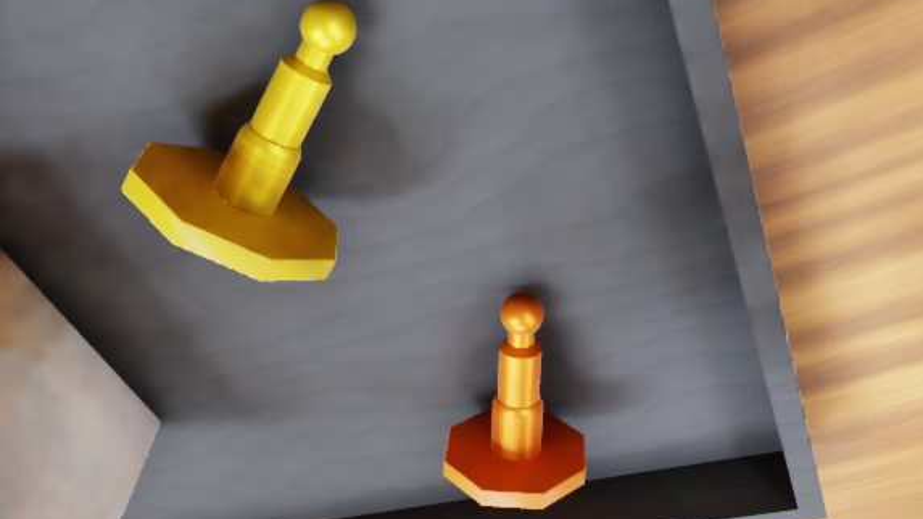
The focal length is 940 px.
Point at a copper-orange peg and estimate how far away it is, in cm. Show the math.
Position in the image: (506, 471)
Endpoints: (515, 293), (515, 507)
Apparent size = 507 - 293 = 214 px
Real size ≈ 3.0 cm
Distance from the camera = focal length * real size / apparent size = 940 * 3.0 / 214 = 13.2 cm
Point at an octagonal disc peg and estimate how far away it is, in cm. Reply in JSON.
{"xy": [248, 237], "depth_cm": 10.1}
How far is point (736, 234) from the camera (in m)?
0.11
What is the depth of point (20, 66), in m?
0.11
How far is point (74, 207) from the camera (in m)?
0.13
